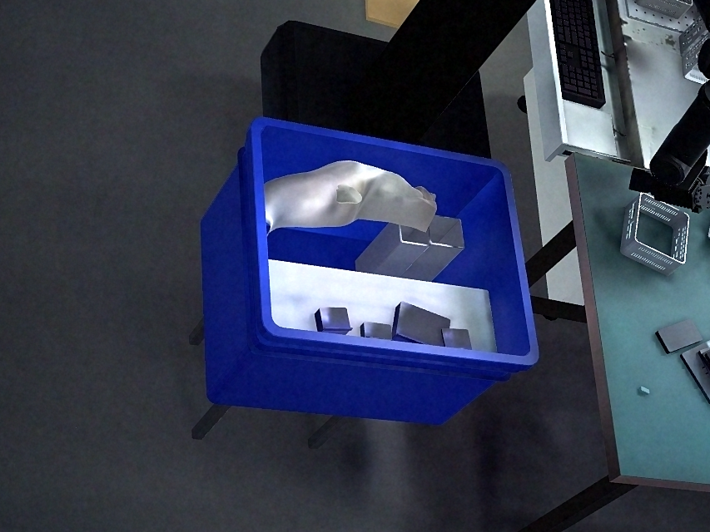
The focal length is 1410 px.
Query: Quick sanity check: pixel (x=375, y=106) more than 7 feet out from the camera? Yes or no?
Result: yes
Query: What is the depth value of pixel (x=340, y=337)?
Result: Looking through the camera, pixel (x=340, y=337) is about 8.9 feet away.
Query: Taking depth into account, what's the distance between pixel (x=375, y=106) and pixel (x=312, y=145)?
Result: The 3D distance between pixel (x=375, y=106) and pixel (x=312, y=145) comes to 1.7 feet.
Query: how far apart pixel (x=340, y=337) and pixel (x=639, y=256)
Result: Pixel (x=639, y=256) lies at a distance from pixel (x=340, y=337) of about 2.4 feet.
Query: Would you say pixel (x=323, y=79) sits under 30 feet away from the camera? Yes or no?
Result: yes
Query: From the camera's point of view, is pixel (x=639, y=256) more than 20 feet away? Yes or no?
Result: no
